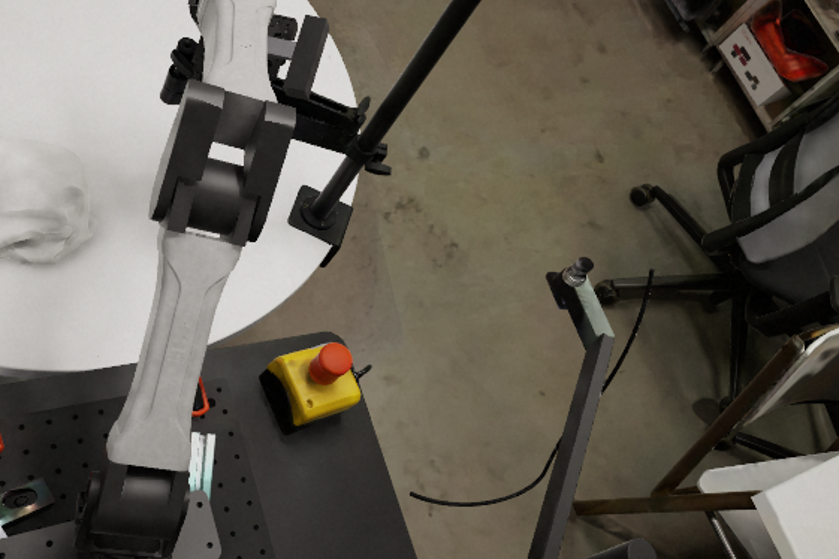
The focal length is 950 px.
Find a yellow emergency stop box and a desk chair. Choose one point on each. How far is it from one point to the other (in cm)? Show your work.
Yellow emergency stop box: pixel (287, 389), depth: about 103.1 cm
Desk chair: pixel (835, 253), depth: about 241.8 cm
Difference across the image: about 120.6 cm
Depth difference = 241.8 - 103.1 = 138.7 cm
Distance = sqrt(difference across the image^2 + depth difference^2) = sqrt(120.6^2 + 138.7^2) = 183.8 cm
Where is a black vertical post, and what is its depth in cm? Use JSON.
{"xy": [373, 133], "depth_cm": 122.2}
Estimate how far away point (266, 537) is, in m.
0.978
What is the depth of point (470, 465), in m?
2.114
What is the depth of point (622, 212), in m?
2.754
